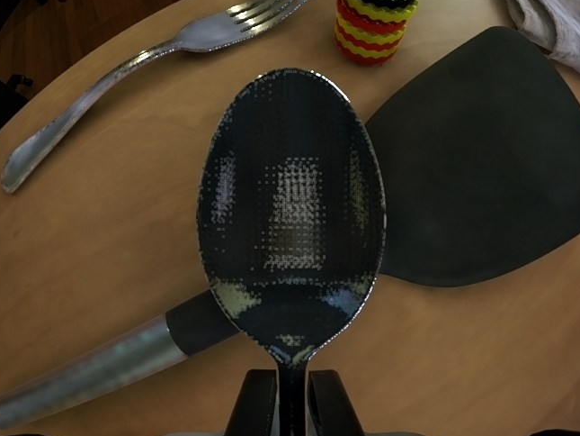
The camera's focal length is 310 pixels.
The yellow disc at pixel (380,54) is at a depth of 0.122m.
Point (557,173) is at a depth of 0.086m.
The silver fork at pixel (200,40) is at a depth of 0.128m.
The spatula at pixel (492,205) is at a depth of 0.098m.
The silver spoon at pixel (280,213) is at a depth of 0.069m.
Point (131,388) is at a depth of 0.111m.
